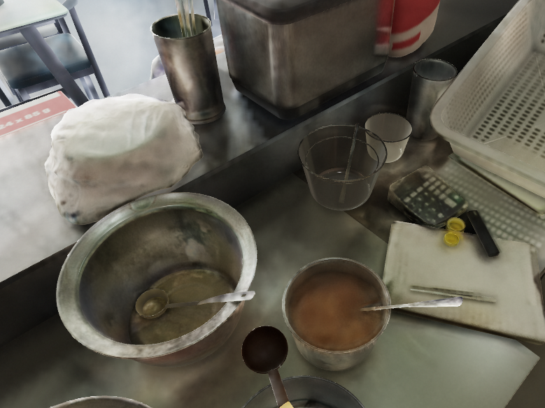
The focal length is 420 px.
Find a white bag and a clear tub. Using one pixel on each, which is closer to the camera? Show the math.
White bag: at (111, 133), depth ≈ 62.3 cm
Clear tub: at (329, 158), depth ≈ 91.7 cm
Compare the depths: 62.3 < 91.7
Answer: white bag
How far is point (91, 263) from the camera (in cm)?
61.1
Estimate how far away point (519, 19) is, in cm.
95.3
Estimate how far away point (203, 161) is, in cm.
75.6
